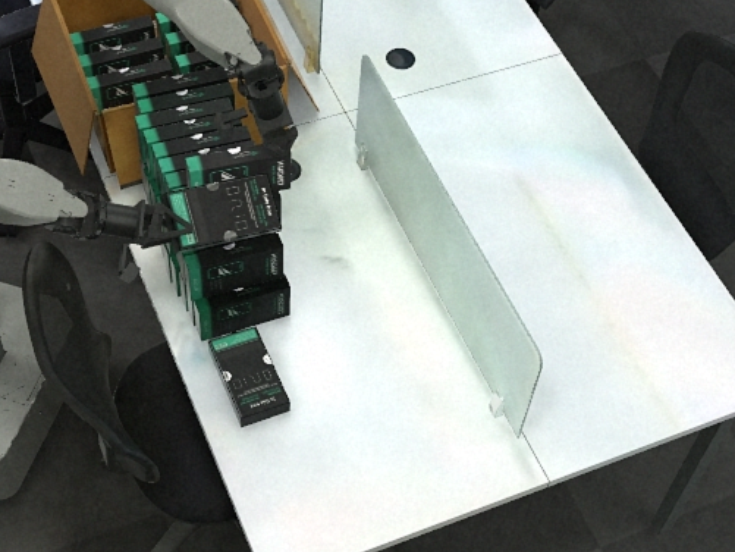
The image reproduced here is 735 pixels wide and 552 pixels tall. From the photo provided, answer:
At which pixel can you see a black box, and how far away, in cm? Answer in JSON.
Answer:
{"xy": [239, 204], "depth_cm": 235.4}

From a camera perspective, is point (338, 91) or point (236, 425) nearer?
point (236, 425)

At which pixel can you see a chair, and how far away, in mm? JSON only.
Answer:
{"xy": [150, 385], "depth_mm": 2963}

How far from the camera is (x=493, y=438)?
2.655 metres

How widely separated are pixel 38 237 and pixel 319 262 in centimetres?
123.4

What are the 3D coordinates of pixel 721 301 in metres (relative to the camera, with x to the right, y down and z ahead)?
(0.790, 0.057, 2.894)

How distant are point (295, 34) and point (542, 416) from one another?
120.7 centimetres

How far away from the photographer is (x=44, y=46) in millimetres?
3113

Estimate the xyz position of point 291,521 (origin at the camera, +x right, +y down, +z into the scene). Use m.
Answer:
(-0.148, 0.478, 2.520)

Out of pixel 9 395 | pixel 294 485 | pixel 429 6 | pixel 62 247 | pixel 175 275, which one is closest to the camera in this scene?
pixel 294 485

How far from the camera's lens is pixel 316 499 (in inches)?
100.43

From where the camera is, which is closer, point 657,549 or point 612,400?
point 612,400

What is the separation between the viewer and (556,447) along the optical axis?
2.652 metres

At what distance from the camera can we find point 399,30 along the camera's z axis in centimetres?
334.4

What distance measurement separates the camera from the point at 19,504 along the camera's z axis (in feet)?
10.794

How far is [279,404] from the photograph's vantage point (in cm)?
263.0

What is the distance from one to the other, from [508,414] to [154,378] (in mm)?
843

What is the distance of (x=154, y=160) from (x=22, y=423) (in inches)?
34.65

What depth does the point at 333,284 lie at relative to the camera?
286.1 centimetres

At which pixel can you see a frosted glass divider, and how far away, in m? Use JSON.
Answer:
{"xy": [390, 168], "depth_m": 2.898}

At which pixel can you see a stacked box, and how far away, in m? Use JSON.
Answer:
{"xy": [231, 316], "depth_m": 2.719}
